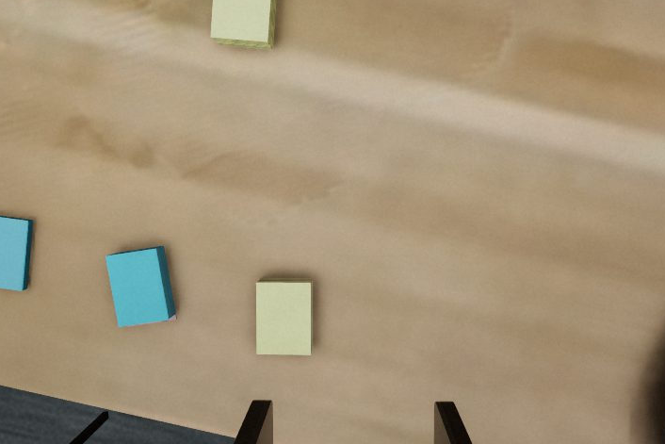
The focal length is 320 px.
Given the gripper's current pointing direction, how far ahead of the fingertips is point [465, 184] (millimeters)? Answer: About 115 millimeters.
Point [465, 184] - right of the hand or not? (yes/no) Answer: Yes
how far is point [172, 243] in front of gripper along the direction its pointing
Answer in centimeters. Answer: That'd be 11.6 centimeters.
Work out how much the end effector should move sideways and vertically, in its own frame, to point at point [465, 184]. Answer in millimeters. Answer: Move 81 millimeters right and 82 millimeters up.
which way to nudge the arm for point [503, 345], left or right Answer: Right, I think.
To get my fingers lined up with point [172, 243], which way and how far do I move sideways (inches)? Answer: Approximately 5.1 inches left.
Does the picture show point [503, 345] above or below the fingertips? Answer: Point [503, 345] appears above the fingertips in the picture.
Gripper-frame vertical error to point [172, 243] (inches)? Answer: It's 1.5 inches up.
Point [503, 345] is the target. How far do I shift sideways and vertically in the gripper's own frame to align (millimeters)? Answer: The gripper should go 111 millimeters right and 36 millimeters down.
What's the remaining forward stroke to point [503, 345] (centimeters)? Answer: It's 11.6 centimeters.
